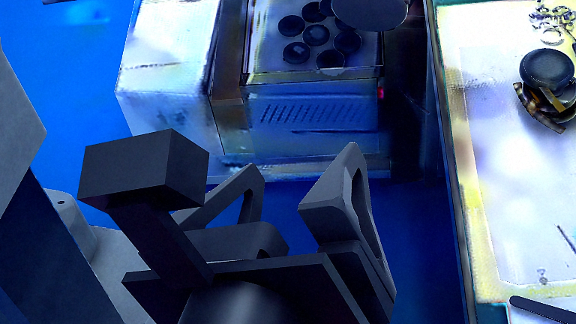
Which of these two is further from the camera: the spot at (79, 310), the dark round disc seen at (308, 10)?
the dark round disc seen at (308, 10)
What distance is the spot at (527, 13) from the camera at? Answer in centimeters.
78.8 cm
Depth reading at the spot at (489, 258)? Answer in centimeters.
63.5 cm
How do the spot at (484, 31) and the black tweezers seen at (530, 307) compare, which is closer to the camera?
the black tweezers seen at (530, 307)
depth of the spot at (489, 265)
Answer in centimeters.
63.1 cm
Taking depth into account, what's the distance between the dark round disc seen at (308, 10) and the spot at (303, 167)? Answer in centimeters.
28.7 cm
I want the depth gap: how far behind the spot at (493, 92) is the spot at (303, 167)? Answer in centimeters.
78.7 cm
